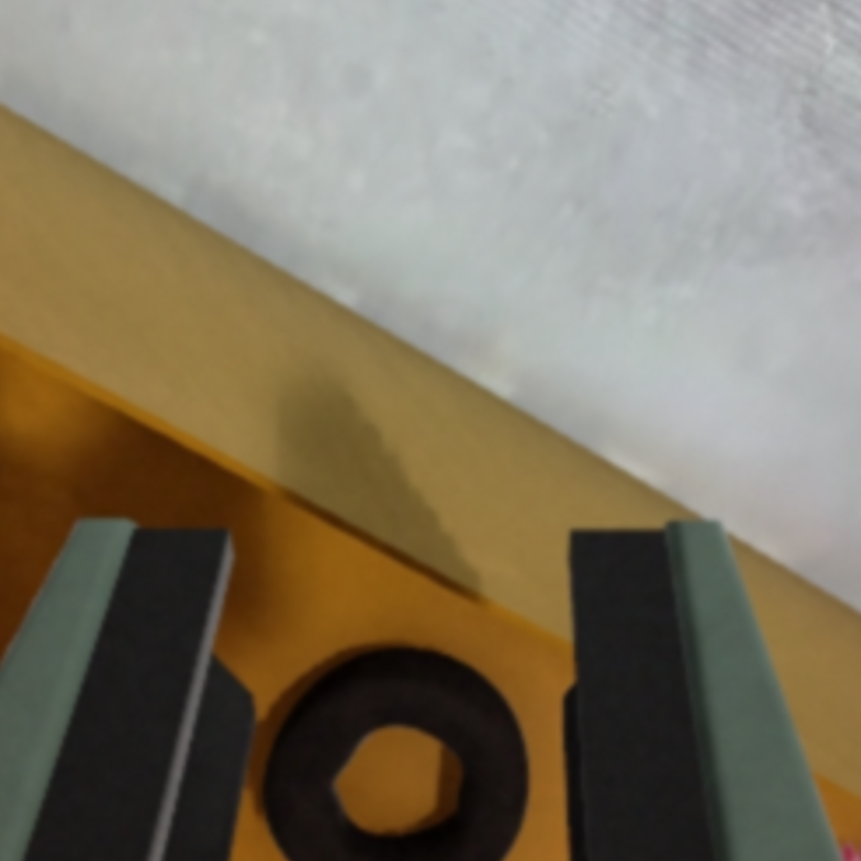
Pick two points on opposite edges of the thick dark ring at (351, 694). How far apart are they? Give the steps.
Actual size: about 4.3 cm
Edges: (262, 780), (527, 780)
Size in pixels = 527 - 262 = 265 px
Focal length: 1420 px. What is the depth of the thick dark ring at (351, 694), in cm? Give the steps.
Distance = focal length * actual size / size in pixels = 1420 * 4.3 / 265 = 23.0 cm
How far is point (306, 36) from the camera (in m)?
0.194
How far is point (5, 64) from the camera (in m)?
0.198
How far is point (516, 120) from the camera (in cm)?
19.6
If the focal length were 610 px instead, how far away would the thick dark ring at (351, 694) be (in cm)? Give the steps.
Distance = focal length * actual size / size in pixels = 610 * 4.3 / 265 = 9.9 cm
